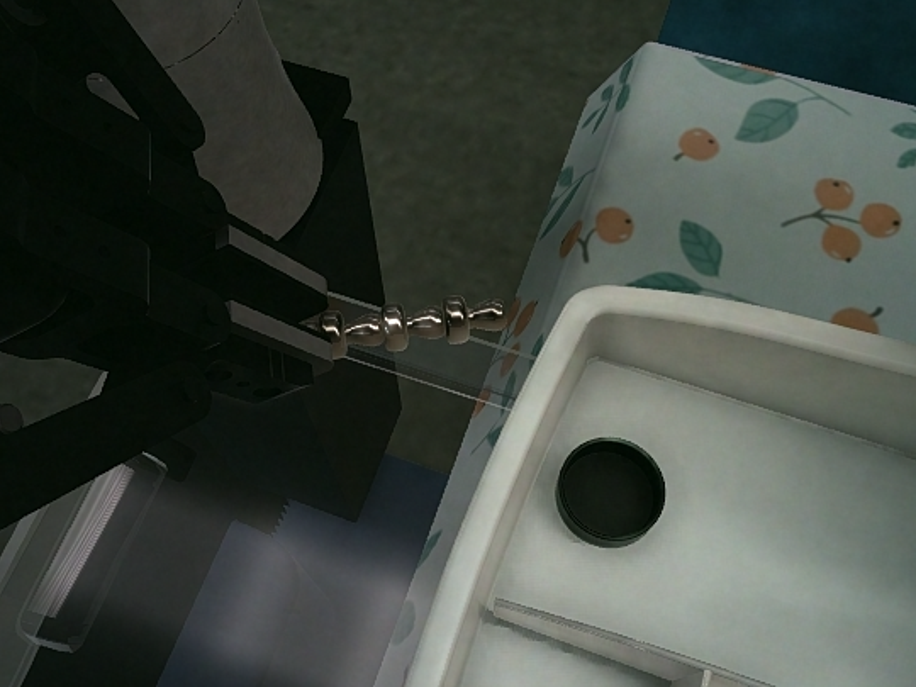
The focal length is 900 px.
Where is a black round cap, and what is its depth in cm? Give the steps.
Pixel: (630, 501)
Edge pixels: (570, 453), (647, 530)
Apparent span = √((647 − 570)² + (530 − 453)²) = 109 px
Physical span ≈ 2.9 cm
Depth = focal length × physical span / apparent span = 900 × 2.9 / 109 = 23.9 cm
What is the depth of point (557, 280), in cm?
51.9
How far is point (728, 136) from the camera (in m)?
0.543
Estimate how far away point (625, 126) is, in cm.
55.0
